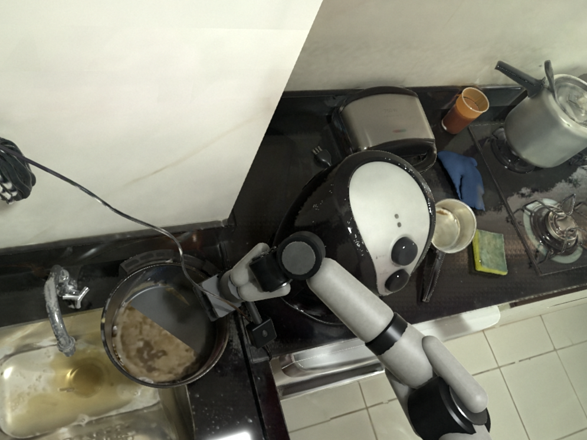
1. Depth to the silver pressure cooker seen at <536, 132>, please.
About 1236 millimeters.
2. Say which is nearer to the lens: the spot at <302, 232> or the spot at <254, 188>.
The spot at <302, 232>.
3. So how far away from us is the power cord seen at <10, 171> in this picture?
About 524 millimeters.
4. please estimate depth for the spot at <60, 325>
About 594 millimeters.
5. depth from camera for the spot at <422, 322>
About 1067 millimeters.
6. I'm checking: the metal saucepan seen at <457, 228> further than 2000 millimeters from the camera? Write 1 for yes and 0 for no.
0
